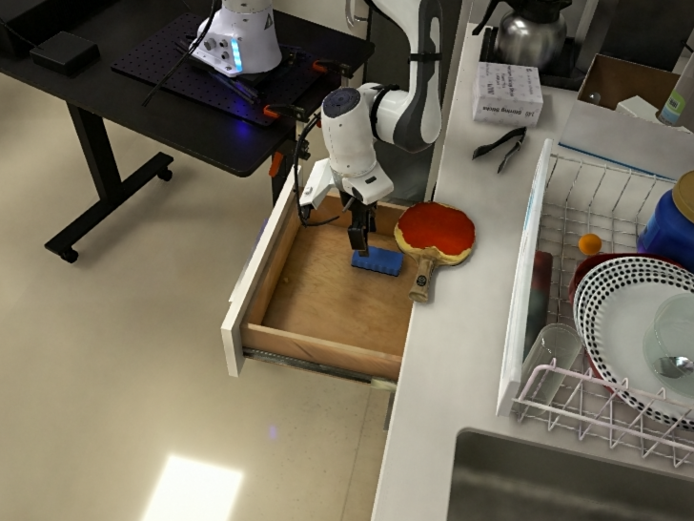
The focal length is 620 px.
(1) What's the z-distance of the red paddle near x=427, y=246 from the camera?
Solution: 1.14 m.
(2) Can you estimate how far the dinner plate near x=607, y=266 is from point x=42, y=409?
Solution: 1.62 m.
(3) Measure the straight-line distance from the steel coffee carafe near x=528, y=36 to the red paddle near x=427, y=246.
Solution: 0.67 m.
